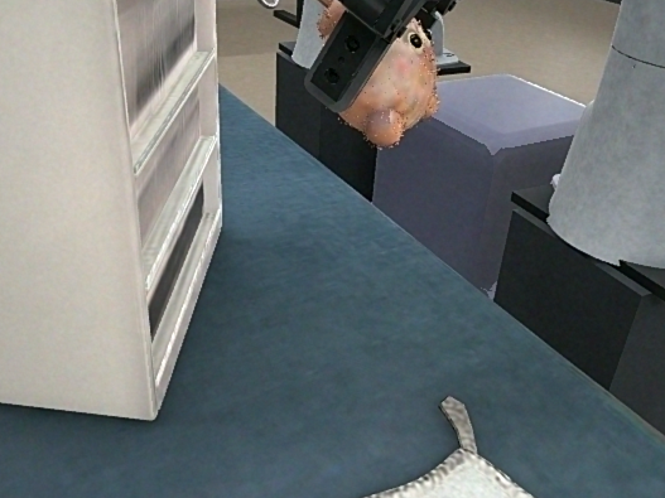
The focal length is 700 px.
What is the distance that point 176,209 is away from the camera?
1.283 ft

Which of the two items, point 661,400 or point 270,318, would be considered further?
point 661,400

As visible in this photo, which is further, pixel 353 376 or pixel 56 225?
pixel 353 376

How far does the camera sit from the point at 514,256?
23.67 inches

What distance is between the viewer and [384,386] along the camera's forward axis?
387 mm

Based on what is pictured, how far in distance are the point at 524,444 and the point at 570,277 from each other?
0.223 meters

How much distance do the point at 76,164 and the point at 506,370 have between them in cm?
25.9

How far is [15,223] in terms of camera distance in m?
0.302

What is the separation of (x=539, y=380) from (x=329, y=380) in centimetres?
12.1

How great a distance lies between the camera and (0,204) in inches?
11.72

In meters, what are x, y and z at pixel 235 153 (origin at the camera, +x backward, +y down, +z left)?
(-0.658, -0.089, 0.090)

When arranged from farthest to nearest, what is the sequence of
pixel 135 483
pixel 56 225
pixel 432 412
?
pixel 432 412 > pixel 135 483 > pixel 56 225

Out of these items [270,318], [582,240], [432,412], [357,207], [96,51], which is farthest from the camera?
[357,207]

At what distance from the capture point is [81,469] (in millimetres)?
326

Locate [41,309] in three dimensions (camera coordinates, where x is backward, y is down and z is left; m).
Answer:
(-0.323, 0.028, 0.133)

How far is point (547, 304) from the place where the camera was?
0.575 meters

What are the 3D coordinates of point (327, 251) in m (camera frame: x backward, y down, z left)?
(-0.512, 0.002, 0.003)

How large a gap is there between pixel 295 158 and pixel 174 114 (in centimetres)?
30.1

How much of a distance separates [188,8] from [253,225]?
0.171m

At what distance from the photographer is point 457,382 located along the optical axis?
0.393 meters

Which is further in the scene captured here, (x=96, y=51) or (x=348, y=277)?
(x=348, y=277)

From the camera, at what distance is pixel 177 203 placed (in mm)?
398

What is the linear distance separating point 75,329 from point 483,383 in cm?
21.9
